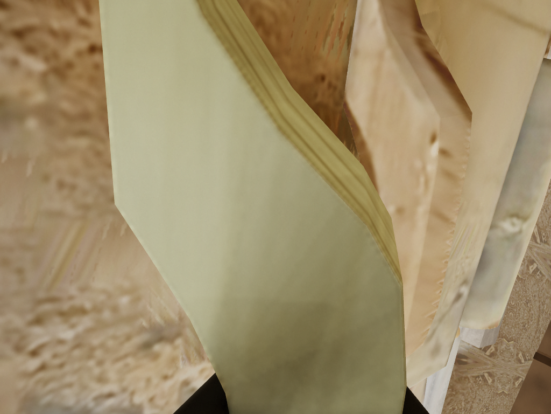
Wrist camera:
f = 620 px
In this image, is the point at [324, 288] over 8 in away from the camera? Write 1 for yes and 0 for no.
0
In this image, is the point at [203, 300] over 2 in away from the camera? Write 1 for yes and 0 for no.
1
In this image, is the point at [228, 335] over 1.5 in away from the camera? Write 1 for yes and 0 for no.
1
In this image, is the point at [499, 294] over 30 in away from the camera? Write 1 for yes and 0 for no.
0
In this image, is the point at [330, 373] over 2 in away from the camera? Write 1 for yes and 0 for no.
1
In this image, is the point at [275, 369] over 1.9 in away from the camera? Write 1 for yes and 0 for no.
1
